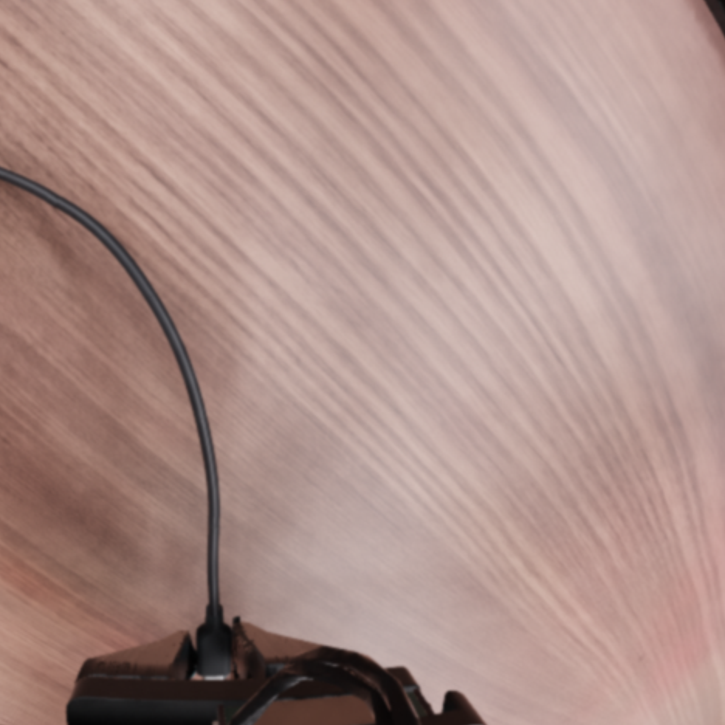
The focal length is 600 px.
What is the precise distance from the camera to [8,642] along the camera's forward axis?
21.0 cm

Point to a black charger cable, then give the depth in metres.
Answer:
(191, 377), 0.148 metres

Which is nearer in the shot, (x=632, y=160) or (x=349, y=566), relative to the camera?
(x=632, y=160)

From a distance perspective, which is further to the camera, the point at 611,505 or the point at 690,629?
the point at 690,629

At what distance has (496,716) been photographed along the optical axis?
31.6 cm

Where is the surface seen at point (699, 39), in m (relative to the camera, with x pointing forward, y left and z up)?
(0.190, -0.143, 0.119)

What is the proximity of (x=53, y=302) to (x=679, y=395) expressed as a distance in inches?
10.12

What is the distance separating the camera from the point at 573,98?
184 millimetres

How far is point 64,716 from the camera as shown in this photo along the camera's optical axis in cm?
23.6

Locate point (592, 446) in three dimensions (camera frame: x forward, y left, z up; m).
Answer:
(0.243, -0.100, -0.036)

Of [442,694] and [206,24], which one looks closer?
[206,24]

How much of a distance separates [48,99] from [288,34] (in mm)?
73

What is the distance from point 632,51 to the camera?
0.603ft

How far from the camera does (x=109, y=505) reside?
194 millimetres

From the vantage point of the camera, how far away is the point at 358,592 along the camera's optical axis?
24.0 cm

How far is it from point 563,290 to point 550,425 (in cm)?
5.4

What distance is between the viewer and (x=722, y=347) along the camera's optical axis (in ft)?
0.812

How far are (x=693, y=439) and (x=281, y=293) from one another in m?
0.215
